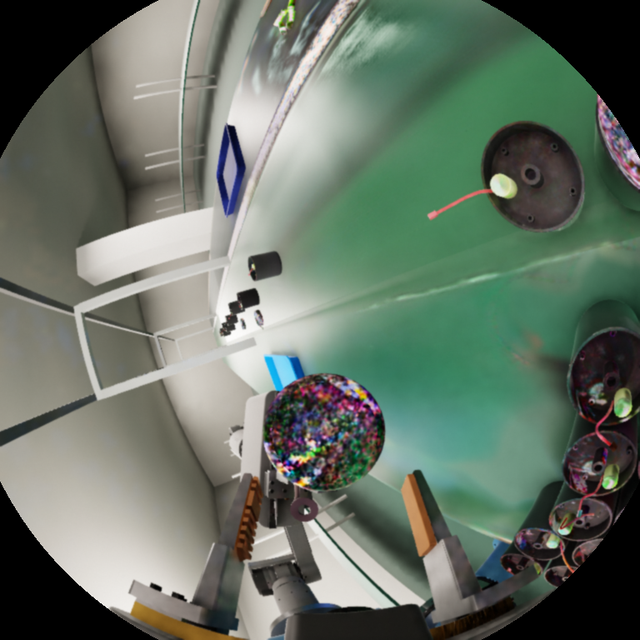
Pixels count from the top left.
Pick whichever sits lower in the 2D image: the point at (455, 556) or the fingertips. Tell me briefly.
The point at (455, 556) is lower in the 2D image.
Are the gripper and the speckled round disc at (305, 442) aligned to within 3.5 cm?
yep
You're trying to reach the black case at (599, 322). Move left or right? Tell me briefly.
Hmm, right.
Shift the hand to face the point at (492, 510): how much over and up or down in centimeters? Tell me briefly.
28.6 cm right and 28.4 cm down, roughly.
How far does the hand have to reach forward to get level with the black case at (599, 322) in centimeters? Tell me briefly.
Looks like 1.8 cm.
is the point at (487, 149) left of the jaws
nope
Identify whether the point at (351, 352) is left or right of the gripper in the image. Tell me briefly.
Hmm, right.
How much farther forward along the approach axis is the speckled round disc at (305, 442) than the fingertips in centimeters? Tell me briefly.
Roughly 3.7 cm ahead of the tips.
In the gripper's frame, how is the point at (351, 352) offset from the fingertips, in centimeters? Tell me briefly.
Go 6.0 cm right, 12.0 cm down and 40.8 cm forward.
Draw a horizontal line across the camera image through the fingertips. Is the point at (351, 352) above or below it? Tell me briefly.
In the camera image, the point at (351, 352) is above the fingertips.
